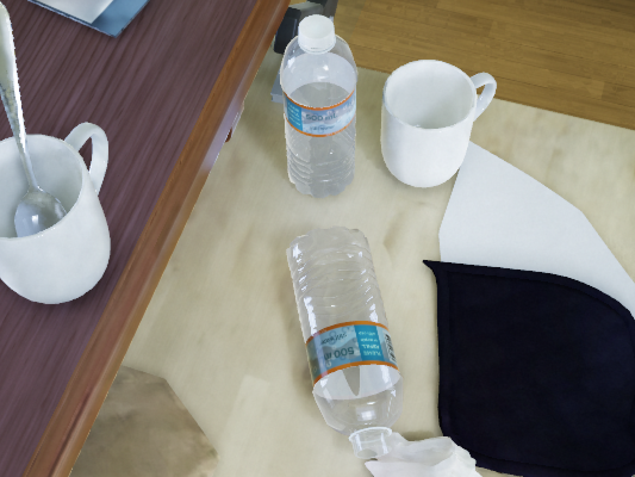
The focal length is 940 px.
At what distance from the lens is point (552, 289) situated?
0.82 metres

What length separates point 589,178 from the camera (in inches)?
35.02

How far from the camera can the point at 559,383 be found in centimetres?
77.3

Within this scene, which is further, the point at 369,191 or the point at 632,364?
the point at 369,191

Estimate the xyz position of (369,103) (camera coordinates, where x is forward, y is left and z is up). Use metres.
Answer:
(0.943, -0.053, 0.136)

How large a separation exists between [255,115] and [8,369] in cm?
40.5

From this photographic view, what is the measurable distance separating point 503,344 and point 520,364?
22mm

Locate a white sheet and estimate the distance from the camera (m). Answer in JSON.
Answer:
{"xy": [509, 218], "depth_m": 0.864}

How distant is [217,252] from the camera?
33.66 inches

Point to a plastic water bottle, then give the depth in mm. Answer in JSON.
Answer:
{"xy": [328, 86], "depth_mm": 748}

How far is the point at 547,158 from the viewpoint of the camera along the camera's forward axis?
0.90 m

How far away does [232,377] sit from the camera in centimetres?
79.0

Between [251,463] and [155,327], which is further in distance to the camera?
[155,327]

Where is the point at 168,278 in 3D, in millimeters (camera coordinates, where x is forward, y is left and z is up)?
(842, 134, -36)

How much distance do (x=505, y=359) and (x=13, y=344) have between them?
39.5 centimetres

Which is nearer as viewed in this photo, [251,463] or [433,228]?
[251,463]

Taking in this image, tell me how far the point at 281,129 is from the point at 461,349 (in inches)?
11.43

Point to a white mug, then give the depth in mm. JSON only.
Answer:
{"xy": [421, 147], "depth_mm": 816}

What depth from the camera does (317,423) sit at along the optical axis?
767 mm

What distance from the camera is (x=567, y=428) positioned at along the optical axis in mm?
752
